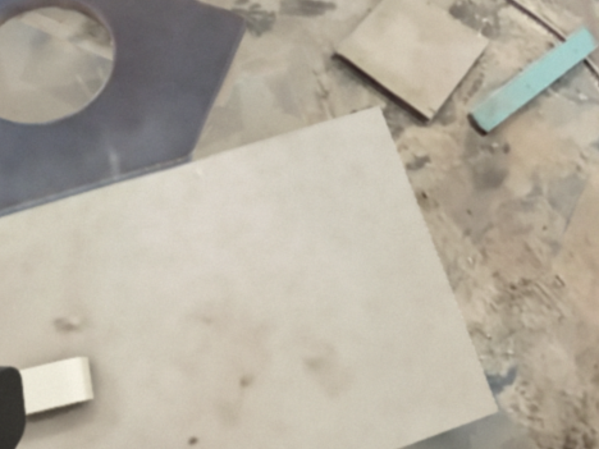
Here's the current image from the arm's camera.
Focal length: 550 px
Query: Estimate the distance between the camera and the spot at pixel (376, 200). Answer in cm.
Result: 34.7 cm, roughly.
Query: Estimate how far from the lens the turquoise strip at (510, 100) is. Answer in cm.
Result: 87.6 cm from the camera.
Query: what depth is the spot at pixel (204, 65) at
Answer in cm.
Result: The camera is 38.8 cm from the spot at pixel (204, 65).
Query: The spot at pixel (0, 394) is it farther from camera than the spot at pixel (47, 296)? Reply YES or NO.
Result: NO.
